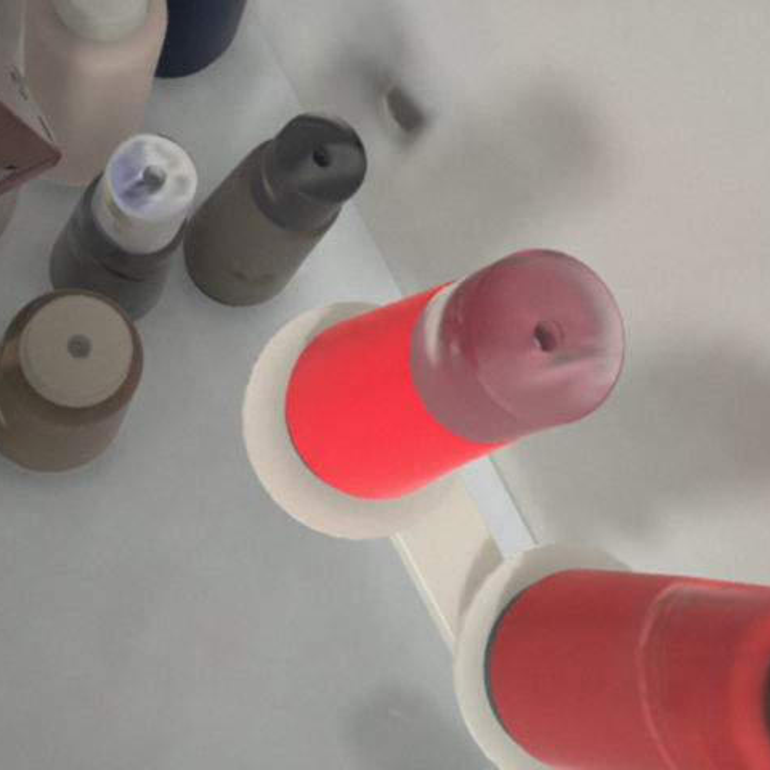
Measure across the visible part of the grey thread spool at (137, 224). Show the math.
Actual span ≈ 3.7 cm
Edges: (78, 200), (182, 242)
Apparent span = √((182 - 78)² + (242 - 200)²) = 112 px
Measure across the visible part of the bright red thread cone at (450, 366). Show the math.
Actual span ≈ 4.1 cm
Edges: (419, 293), (488, 453)
Apparent span = √((488 - 419)² + (453 - 293)²) = 174 px
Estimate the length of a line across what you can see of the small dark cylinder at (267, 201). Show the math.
Actual span ≈ 3.9 cm
Edges: (232, 171), (317, 244)
Apparent span = √((317 - 232)² + (244 - 171)²) = 112 px
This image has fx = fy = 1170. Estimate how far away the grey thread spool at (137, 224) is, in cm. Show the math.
Distance from the camera = focal length × actual span / apparent span = 1170 × 3.7 / 112 = 38.7 cm
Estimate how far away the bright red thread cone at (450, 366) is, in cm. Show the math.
Distance from the camera = focal length × actual span / apparent span = 1170 × 4.1 / 174 = 27.6 cm
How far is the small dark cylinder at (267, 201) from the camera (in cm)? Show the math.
Distance from the camera = focal length × actual span / apparent span = 1170 × 3.9 / 112 = 40.7 cm
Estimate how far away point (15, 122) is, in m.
0.151
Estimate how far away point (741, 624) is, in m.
0.240
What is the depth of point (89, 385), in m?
0.350
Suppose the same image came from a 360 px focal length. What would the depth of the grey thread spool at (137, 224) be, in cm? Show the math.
Distance from the camera = focal length × actual span / apparent span = 360 × 3.7 / 112 = 11.9 cm
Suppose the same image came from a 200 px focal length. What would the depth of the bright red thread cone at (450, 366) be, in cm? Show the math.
Distance from the camera = focal length × actual span / apparent span = 200 × 4.1 / 174 = 4.7 cm
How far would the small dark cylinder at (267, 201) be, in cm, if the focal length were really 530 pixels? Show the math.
Distance from the camera = focal length × actual span / apparent span = 530 × 3.9 / 112 = 18.5 cm
